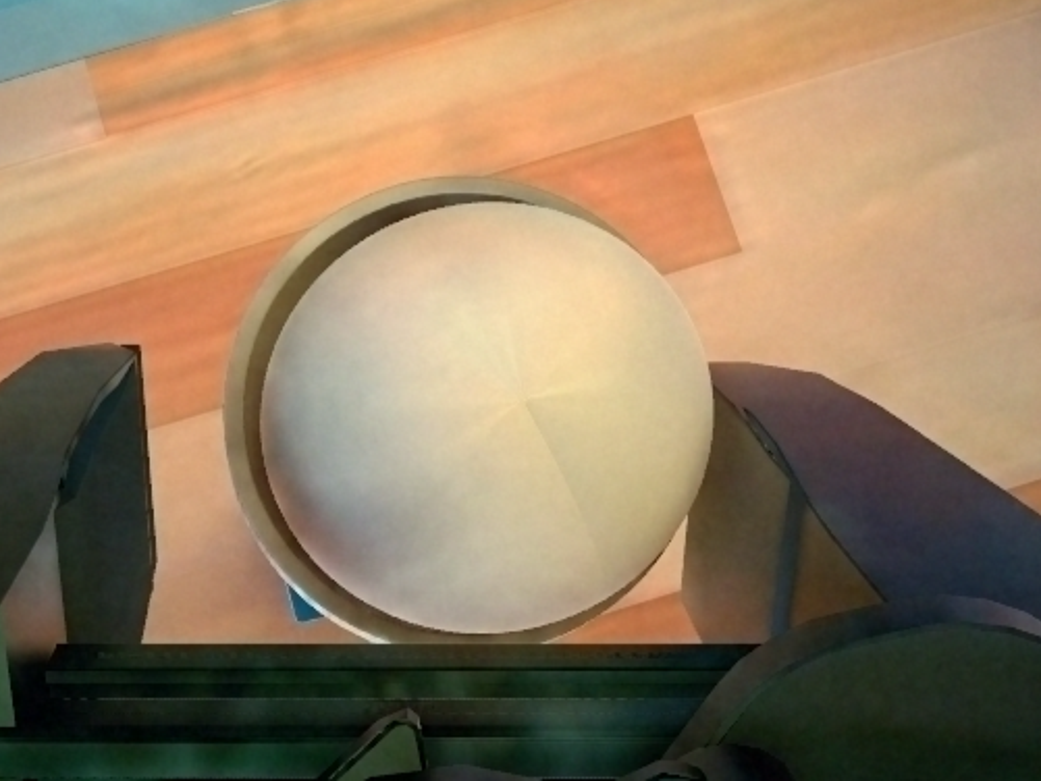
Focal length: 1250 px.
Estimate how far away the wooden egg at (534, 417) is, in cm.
10.5
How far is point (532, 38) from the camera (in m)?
0.258
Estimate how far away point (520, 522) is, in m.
0.097
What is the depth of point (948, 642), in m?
0.066
